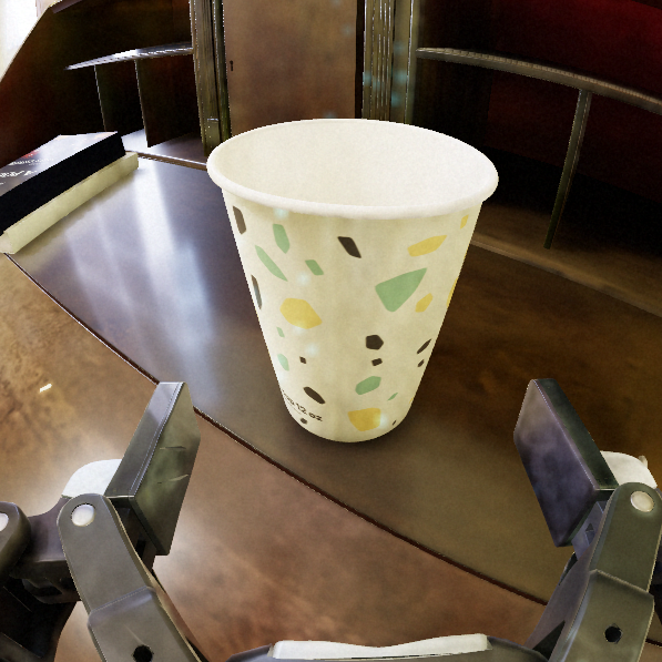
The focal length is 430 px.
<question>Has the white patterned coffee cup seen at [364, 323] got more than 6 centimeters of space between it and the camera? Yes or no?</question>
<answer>yes</answer>
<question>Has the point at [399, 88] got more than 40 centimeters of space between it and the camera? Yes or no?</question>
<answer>no</answer>
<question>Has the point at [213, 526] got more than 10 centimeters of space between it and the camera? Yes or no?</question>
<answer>yes</answer>
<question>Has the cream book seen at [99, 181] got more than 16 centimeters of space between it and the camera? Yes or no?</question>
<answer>yes</answer>
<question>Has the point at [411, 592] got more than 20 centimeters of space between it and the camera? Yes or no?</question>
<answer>no</answer>
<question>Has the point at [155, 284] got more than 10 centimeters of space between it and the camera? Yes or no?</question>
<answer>yes</answer>
